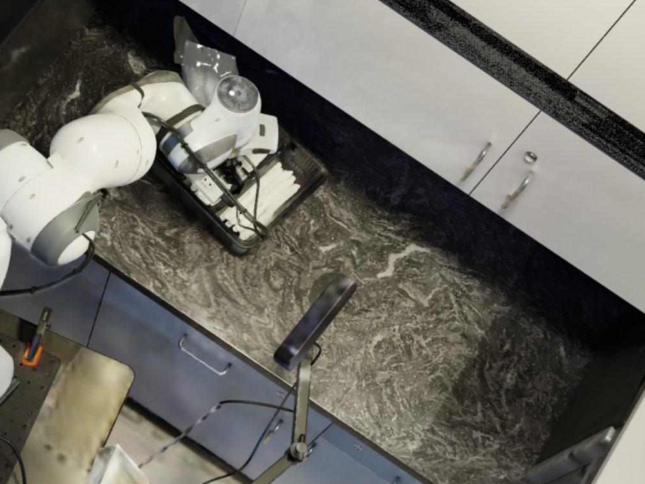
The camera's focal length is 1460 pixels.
Prompt: What distance separates the disposable knife at column 283, row 186 from the camera, in metres? Answer in JSON.
Response: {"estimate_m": 2.75}

Prompt: Checking: how far is the spot at column 399, row 452 from my camera right now, in metres? Answer in JSON.
Response: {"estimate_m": 2.68}

Prompt: Say the depth of the spot at column 122, row 11. Measure in metres. Answer in JSON.
Response: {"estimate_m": 2.84}

Prompt: Distance of the disposable knife at column 283, row 186 relative to the spot at column 399, row 452, in metres? Answer in JSON.
Response: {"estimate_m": 0.54}

Prompt: Camera distance of the spot at column 326, row 282, in metres? Answer in JSON.
Response: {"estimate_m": 2.75}

Prompt: Find the depth of the spot at column 513, row 219. Measure in metres. Answer in JSON.
Response: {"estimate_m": 2.35}

Prompt: Using depth, how far is the spot at column 122, row 11 from the spot at column 90, row 217, in metres? Answer in JSON.
Response: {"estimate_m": 0.91}

